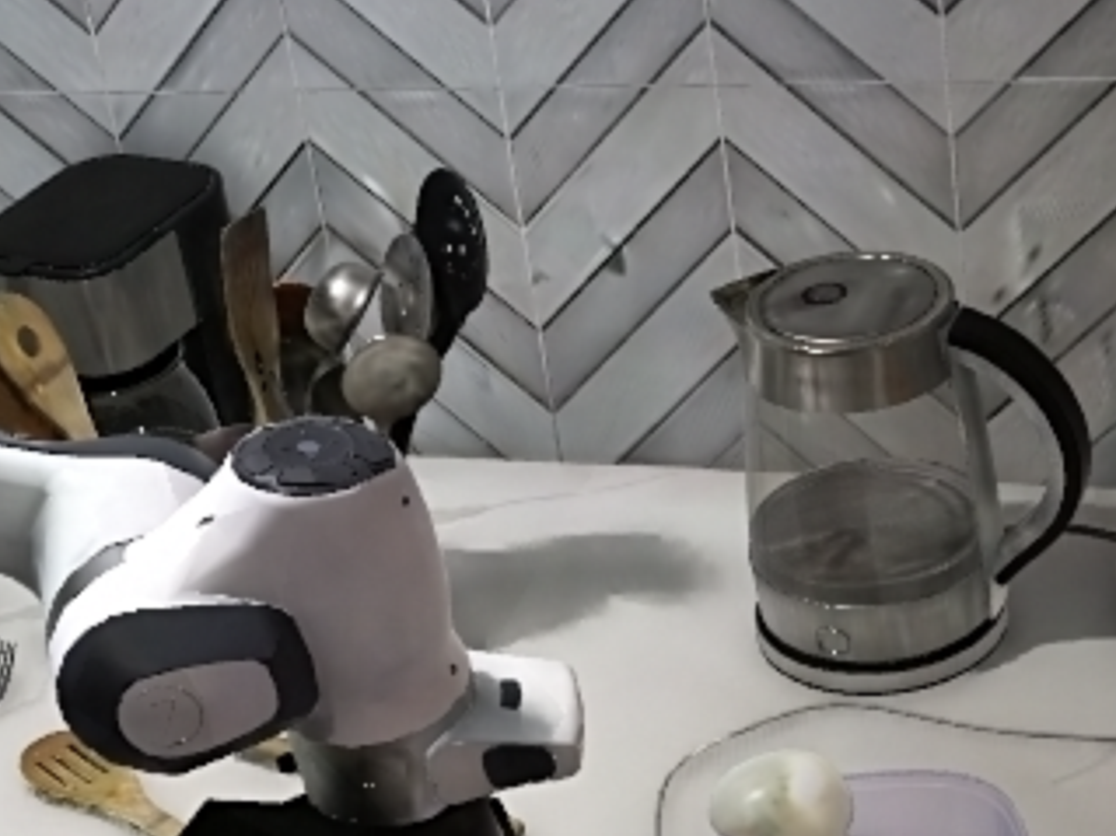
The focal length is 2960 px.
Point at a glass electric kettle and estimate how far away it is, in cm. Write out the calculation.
Location: (893, 445)
Opposite edges: (883, 252), (941, 647)
Size in the image = √((941 - 883)² + (647 - 252)²) = 399 px
True size ≈ 24.2 cm
Depth = focal length × true size / size in the image = 2960 × 24.2 / 399 = 179.5 cm
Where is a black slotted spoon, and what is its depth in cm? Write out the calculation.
Location: (439, 218)
Opposite edges: (444, 168), (460, 321)
Size in the image = √((460 - 444)² + (321 - 168)²) = 154 px
True size ≈ 9.6 cm
Depth = focal length × true size / size in the image = 2960 × 9.6 / 154 = 184.5 cm
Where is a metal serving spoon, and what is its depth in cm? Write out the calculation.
Location: (379, 376)
Opposite edges: (356, 412), (426, 342)
Size in the image = √((426 - 356)² + (412 - 342)²) = 99 px
True size ≈ 6.2 cm
Depth = focal length × true size / size in the image = 2960 × 6.2 / 99 = 185.4 cm
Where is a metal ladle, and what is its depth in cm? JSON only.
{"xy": [341, 302], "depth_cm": 181.2}
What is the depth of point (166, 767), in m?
1.271
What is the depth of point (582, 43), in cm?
193.0
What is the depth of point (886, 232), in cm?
191.5
